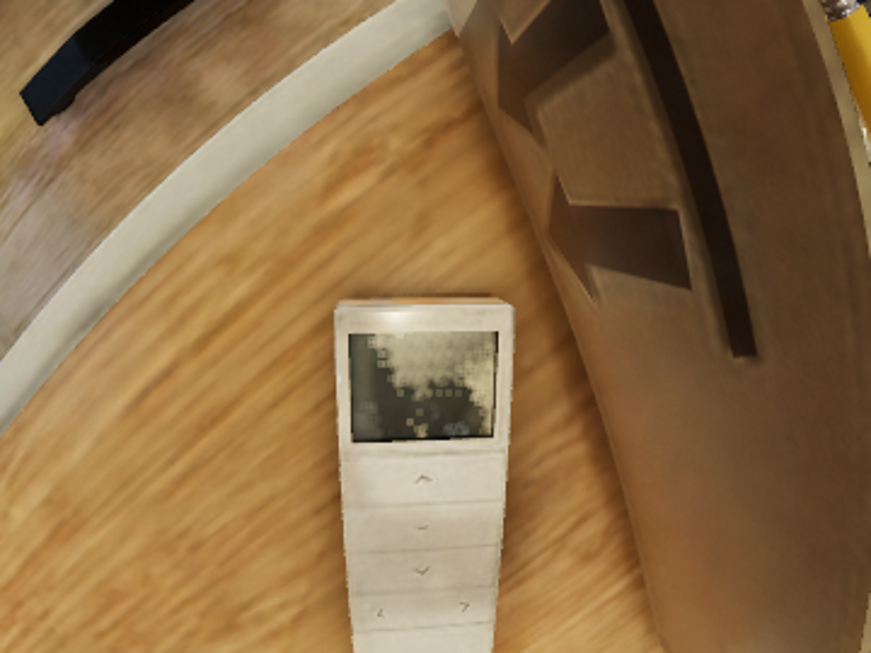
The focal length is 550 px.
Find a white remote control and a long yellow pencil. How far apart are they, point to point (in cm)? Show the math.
White remote control: at (410, 388), depth ≈ 12.9 cm
Long yellow pencil: at (862, 49), depth ≈ 4.5 cm
Difference across the image ≈ 7.3 cm
Depth difference = 12.9 - 4.5 = 8.4 cm
Total distance = √(difference across the image² + depth difference²) = √(7.3² + 8.4²) = 11.1 cm
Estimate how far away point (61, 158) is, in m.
0.729
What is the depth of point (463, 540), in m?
0.142
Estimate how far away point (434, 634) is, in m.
0.149
